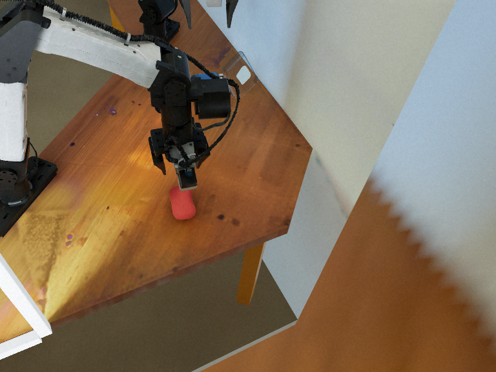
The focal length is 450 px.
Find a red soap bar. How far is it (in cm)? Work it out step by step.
Location: (185, 198)
Edge pixels: (171, 204), (192, 200)
Apparent span = sqrt((192 - 171)^2 + (204 - 200)^2) = 21 px
Actual span ≈ 4.5 cm
Distance = focal length * actual span / apparent span = 450 * 4.5 / 21 = 96.4 cm
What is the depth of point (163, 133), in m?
0.873
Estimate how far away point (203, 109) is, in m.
0.810
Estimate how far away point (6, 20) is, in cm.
66.8
